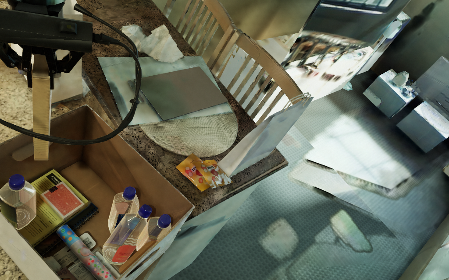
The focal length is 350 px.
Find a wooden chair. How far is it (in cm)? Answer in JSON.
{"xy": [249, 49], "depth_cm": 154.5}
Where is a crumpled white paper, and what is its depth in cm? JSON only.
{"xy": [155, 48], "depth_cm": 134.2}
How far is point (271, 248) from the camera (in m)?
2.172
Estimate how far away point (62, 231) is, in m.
0.894
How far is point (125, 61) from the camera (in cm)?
127.3
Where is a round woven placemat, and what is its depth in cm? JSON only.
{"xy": [195, 141], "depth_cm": 116.5}
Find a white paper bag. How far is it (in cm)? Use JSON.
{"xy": [261, 148], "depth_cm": 109.7}
